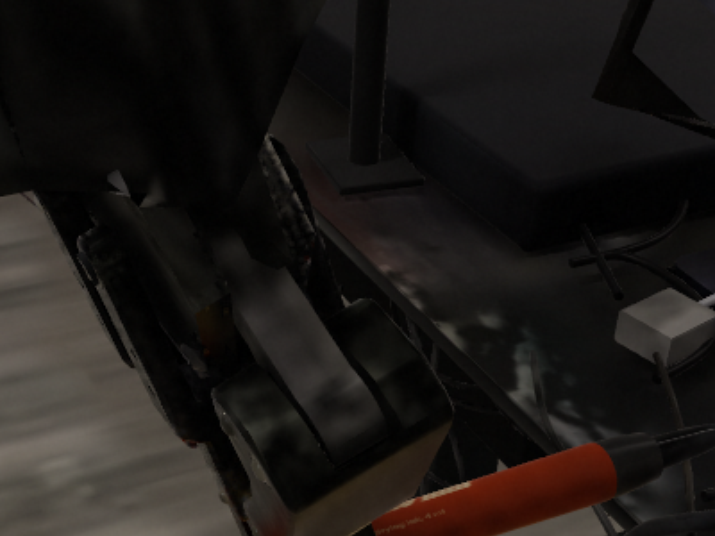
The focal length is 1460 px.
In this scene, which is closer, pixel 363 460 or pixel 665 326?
pixel 363 460

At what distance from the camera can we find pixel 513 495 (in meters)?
0.31

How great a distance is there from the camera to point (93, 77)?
0.18m

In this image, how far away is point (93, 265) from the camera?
0.718ft

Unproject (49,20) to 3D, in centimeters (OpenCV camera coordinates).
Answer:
(-3.8, -3.0, 17.9)

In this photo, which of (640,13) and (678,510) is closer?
(640,13)

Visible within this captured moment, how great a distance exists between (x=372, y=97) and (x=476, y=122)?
70mm

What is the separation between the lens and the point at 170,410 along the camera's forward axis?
0.24 metres

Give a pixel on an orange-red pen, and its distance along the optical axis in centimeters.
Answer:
(587,469), 32.1 centimeters

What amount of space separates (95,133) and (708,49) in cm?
97.2

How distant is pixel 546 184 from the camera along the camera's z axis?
0.90 m

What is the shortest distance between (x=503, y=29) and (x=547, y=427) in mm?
456

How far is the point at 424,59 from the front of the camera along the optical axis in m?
1.07

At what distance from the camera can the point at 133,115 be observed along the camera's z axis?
0.19 meters

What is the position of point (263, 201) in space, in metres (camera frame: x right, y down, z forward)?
(-0.013, -0.009, 0.201)

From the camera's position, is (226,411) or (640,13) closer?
(226,411)

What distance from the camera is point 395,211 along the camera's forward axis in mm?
965

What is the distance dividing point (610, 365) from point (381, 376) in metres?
0.63
